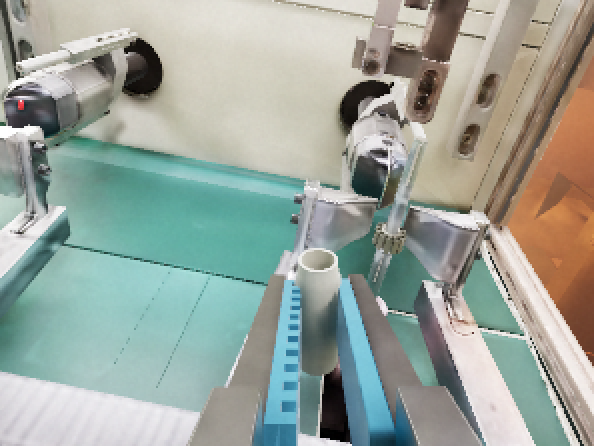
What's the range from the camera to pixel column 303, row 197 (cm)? 21.7cm or so.
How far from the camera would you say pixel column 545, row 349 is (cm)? Depth: 31.3cm.
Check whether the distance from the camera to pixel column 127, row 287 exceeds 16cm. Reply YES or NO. YES
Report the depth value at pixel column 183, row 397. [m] Approximately 0.252m.
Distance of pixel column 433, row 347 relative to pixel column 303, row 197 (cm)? I get 11.8cm.
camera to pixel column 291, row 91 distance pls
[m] 0.394m or so.
